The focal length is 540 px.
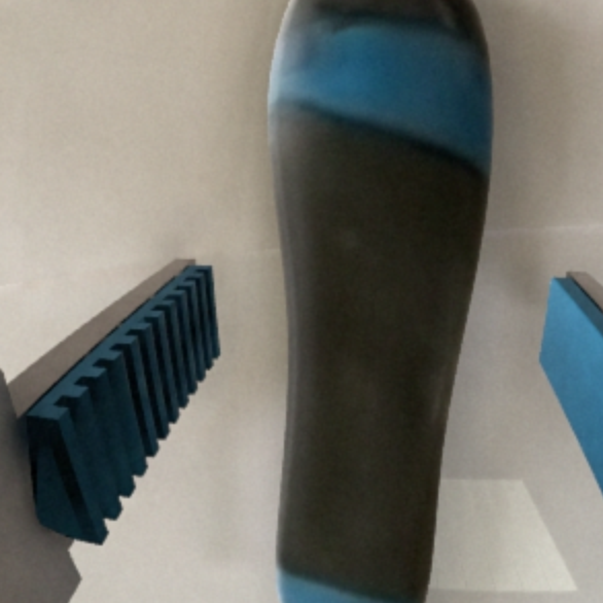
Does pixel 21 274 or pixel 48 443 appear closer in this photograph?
pixel 48 443

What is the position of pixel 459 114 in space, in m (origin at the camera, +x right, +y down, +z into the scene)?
(0.027, -0.033, 0.088)

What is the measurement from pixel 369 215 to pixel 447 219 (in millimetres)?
14

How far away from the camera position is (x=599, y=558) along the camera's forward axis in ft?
0.333

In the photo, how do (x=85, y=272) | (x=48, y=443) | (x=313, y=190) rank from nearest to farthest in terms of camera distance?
(x=48, y=443) < (x=313, y=190) < (x=85, y=272)

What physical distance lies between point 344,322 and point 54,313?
0.070 m

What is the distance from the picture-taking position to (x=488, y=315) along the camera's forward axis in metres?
0.101

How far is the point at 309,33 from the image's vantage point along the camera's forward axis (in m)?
0.090

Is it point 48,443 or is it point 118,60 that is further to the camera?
point 118,60

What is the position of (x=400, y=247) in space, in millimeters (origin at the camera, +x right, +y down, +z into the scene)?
(17, -9, 91)

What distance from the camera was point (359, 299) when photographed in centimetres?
9.3

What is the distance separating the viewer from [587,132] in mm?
93

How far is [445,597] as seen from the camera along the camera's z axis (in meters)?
0.109

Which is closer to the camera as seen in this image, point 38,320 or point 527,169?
point 527,169

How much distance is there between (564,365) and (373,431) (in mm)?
38

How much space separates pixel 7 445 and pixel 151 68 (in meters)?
0.091

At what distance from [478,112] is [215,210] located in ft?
0.180

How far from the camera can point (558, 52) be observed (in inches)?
3.64

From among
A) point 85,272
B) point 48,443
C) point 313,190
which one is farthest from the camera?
point 85,272

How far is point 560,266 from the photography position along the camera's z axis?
3.82 inches

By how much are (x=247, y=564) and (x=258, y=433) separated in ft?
0.113

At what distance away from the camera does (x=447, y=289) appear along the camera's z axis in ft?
0.304

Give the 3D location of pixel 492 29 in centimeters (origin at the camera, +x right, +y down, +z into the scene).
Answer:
(3.7, -5.6, 9.4)
